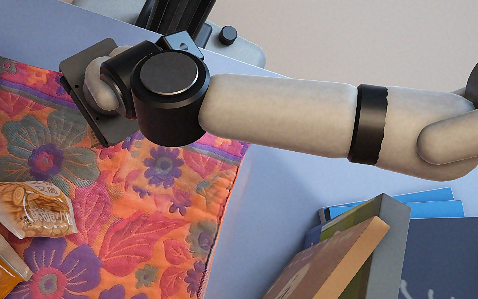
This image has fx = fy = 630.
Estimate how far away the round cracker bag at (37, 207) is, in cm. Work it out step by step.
Physical span ≈ 6.8 cm
Edge pixels: (37, 180), (39, 236)
Span in pixels = √((39 - 37)² + (236 - 180)²) = 56 px
Distance = focal length · physical span / span in pixels = 630 · 6.8 / 56 = 76.5 cm
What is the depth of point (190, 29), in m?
1.21
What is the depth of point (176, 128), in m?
0.51
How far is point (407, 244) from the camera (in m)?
0.85
